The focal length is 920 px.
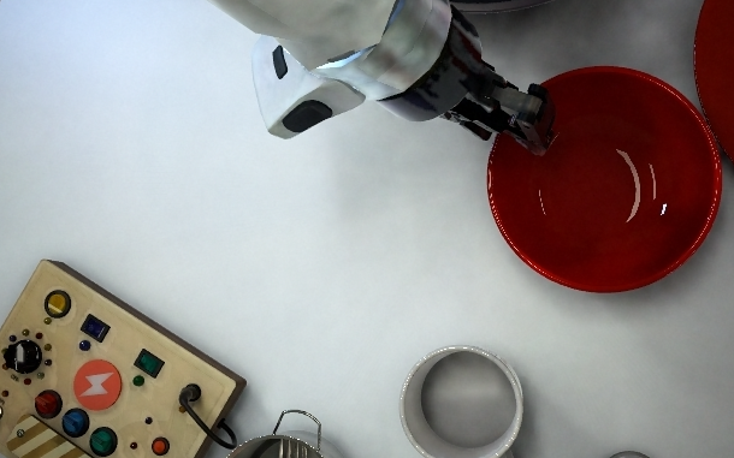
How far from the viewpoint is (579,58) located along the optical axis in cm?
72.5

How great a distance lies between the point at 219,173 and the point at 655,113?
0.347m

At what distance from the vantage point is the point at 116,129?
2.579ft

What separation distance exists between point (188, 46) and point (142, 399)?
297mm

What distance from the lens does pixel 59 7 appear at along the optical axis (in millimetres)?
809

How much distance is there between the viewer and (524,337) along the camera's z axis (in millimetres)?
707

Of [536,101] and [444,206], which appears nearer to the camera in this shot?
[536,101]

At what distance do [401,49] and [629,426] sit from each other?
0.355 metres

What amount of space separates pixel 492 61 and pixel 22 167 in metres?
0.411

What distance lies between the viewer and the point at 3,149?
2.631 feet

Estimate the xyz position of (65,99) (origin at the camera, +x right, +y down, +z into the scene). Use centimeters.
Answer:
(-26.1, -11.2, 79.8)

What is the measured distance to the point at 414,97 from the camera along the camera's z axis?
1.786 feet

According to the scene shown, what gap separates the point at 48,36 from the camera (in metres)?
0.808

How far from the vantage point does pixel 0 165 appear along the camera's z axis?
0.801 m

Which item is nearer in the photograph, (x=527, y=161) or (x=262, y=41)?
(x=262, y=41)

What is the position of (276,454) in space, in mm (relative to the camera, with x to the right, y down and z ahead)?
(-72, 179, 728)

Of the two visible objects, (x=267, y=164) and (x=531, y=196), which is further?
(x=267, y=164)
